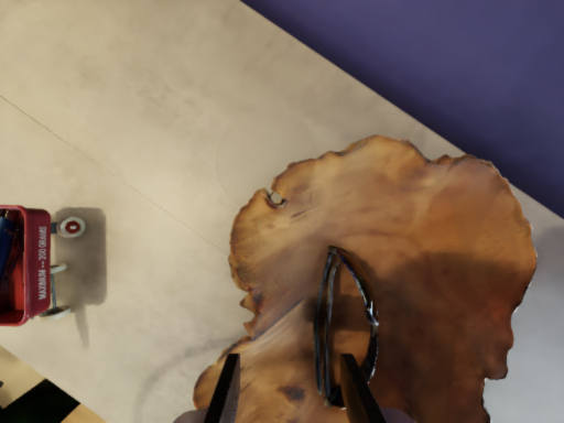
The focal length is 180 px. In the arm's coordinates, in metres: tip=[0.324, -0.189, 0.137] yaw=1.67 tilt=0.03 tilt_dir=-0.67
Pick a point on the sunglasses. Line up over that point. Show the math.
Sunglasses: pixel (372, 347)
Spot straight below the gripper: (288, 311)
Gap right in the picture ≈ 0.066 m
Gap up in the picture ≈ -0.020 m
Picture right, in the arm's axes = (cos(yaw), sin(yaw)) = (cos(1.67), sin(1.67)) = (-0.099, 0.995)
Picture up, in the arm's axes = (-sin(yaw), cos(yaw)) = (-0.995, -0.099)
Move = gap right * picture right + gap up * picture up = 0.066 * (-0.099, 0.995) + (-0.020) * (-0.995, -0.099) = (0.013, 0.068) m
New position = tip + move = (0.324, -0.189) + (0.013, 0.068) = (0.337, -0.121) m
Distance to move = sqrt(0.013^2 + 0.068^2) = 0.069 m
Already lined up (within 0.02 m)? 0.069 >= 0.02, so no
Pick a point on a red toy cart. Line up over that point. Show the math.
Red toy cart: pixel (19, 293)
Spot straight below the gripper: (288, 311)
Gap right in the picture ≈ -0.250 m
Gap up in the picture ≈ 0.013 m
Picture right, in the arm's axes = (cos(yaw), sin(yaw)) = (cos(1.67), sin(1.67)) = (-0.099, 0.995)
Picture up, in the arm's axes = (-sin(yaw), cos(yaw)) = (-0.995, -0.099)
Move = gap right * picture right + gap up * picture up = -0.250 * (-0.099, 0.995) + 0.013 * (-0.995, -0.099) = (0.012, -0.250) m
New position = tip + move = (0.324, -0.189) + (0.012, -0.250) = (0.336, -0.439) m
Distance to move = sqrt(0.012^2 + (-0.250)^2) = 0.250 m
Already lined up (within 0.02 m)? 0.250 >= 0.02, so no
